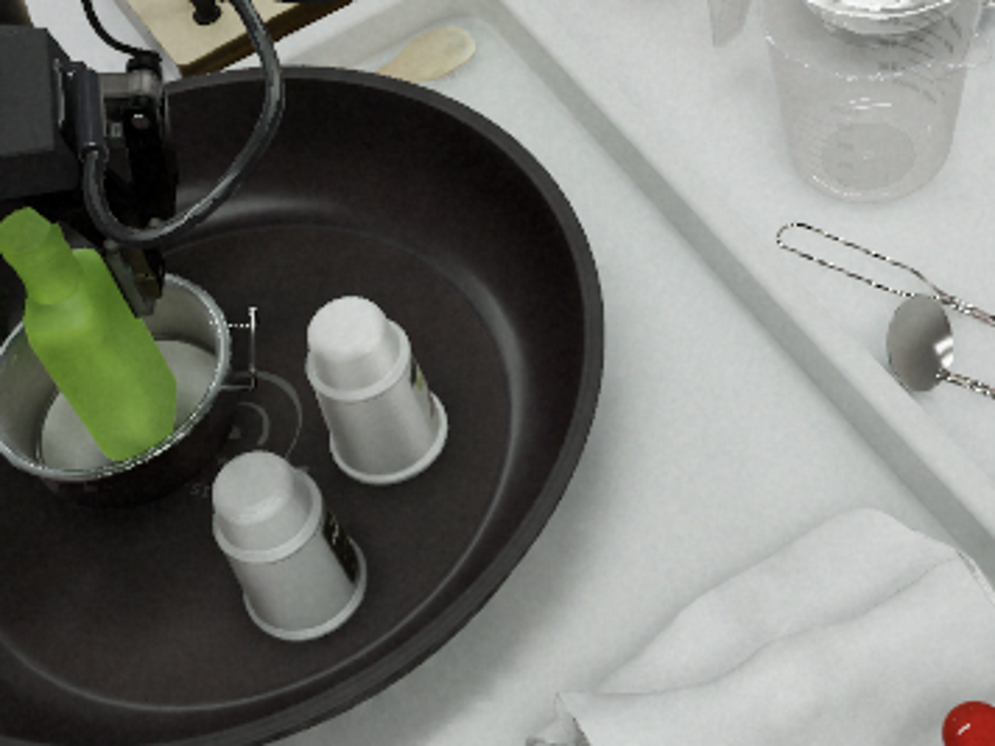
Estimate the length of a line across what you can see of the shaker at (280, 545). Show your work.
Real size ≈ 3.8 cm
Endpoints: (233, 569), (335, 519)
Size in the image = √((335 - 233)² + (569 - 519)²) = 114 px
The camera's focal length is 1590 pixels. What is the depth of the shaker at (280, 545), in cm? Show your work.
Distance = focal length · real size / size in the image = 1590 · 3.8 / 114 = 53.0 cm
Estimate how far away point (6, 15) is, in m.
0.47
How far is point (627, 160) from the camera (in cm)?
67.2
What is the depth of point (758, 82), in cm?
70.9
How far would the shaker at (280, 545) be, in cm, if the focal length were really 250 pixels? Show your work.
Distance = focal length · real size / size in the image = 250 · 3.8 / 114 = 8.3 cm
